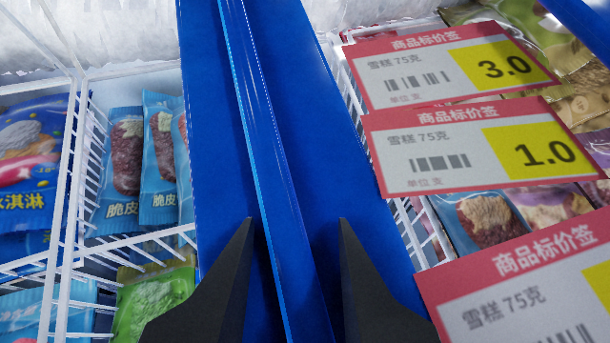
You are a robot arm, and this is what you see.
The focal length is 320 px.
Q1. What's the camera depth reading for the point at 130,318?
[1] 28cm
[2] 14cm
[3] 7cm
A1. 1

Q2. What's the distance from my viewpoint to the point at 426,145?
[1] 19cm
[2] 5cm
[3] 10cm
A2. 3

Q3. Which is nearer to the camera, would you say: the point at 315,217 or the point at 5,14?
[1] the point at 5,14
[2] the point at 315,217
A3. 2

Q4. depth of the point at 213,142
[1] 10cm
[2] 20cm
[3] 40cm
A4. 1

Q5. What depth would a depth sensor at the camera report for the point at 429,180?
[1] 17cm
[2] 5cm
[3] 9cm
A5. 3

